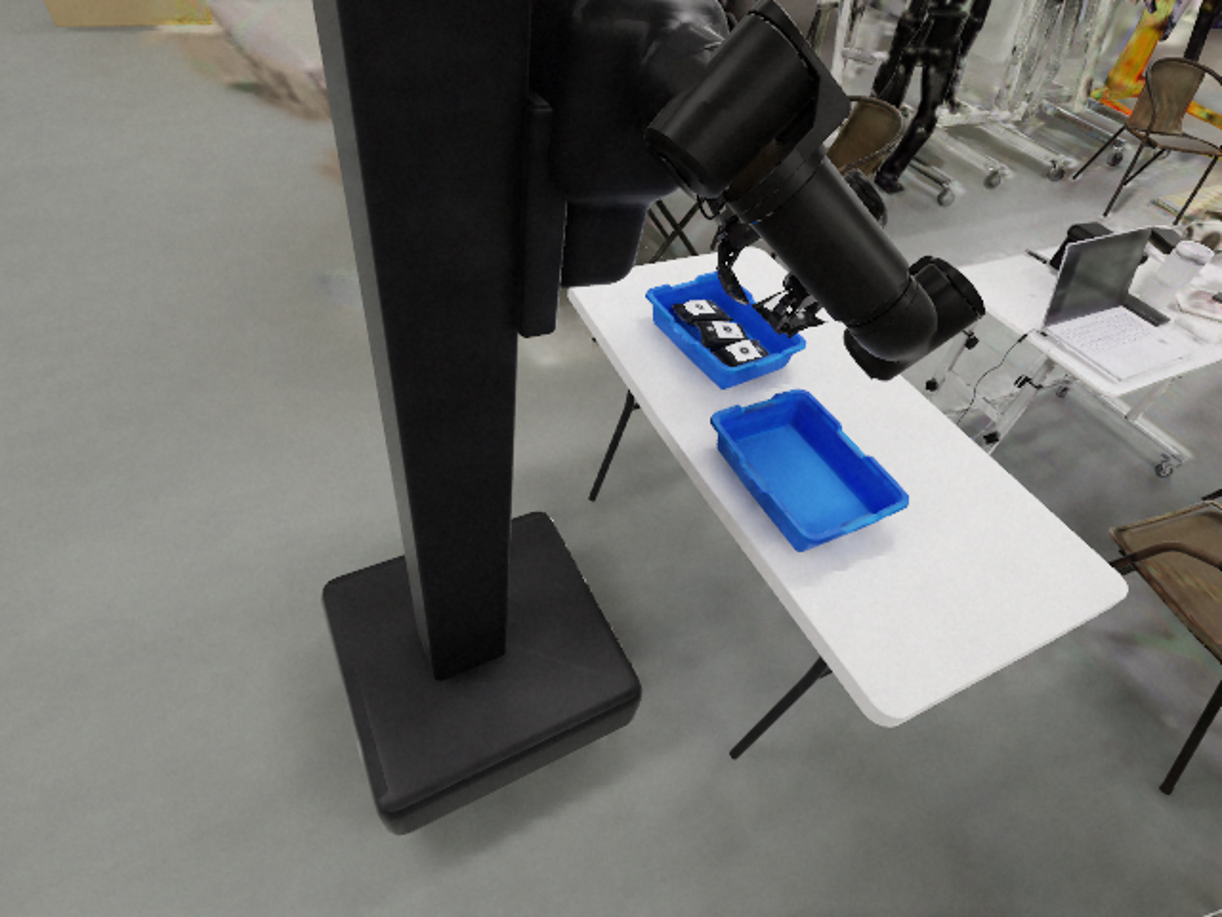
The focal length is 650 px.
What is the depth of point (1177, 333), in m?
1.852
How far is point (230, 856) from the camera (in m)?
1.377
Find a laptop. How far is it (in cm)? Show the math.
Location: (1106, 285)
Endpoints: (1085, 240), (1128, 377)
Apparent size = √((1128 − 1085)² + (377 − 240)²) = 144 px
Real size ≈ 37.2 cm
Distance from the camera = focal length × real size ÷ apparent size = 650 × 37.2 ÷ 144 = 167.9 cm
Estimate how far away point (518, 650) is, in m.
1.465
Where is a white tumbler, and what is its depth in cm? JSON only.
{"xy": [1175, 270], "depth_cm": 183.8}
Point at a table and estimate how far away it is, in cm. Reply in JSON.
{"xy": [1014, 295], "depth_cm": 190.1}
